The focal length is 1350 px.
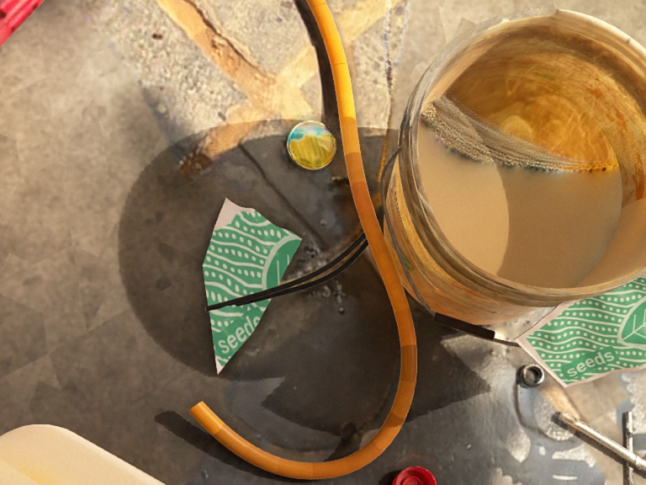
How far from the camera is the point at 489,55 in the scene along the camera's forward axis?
1264 mm

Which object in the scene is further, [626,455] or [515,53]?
[626,455]

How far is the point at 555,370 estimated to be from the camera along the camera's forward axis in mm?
1192

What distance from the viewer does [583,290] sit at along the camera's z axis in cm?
113.4

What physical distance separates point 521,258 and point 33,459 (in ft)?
2.073

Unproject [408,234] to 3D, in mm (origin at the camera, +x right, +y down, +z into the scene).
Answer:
(79, -7, 1255)

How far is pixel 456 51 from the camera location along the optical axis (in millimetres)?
1189

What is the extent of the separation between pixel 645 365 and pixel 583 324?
0.236 ft

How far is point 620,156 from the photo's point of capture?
51.78 inches

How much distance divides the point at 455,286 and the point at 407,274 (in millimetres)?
45

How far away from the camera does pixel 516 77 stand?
133.0 cm

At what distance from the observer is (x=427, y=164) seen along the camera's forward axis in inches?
50.50

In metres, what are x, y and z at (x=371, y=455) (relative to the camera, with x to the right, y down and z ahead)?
(0.047, 0.208, 1.320)

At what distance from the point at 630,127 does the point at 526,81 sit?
11.6cm

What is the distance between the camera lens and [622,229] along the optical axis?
1.282m

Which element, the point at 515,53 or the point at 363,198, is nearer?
the point at 515,53

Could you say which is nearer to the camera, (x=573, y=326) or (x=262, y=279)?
(x=573, y=326)

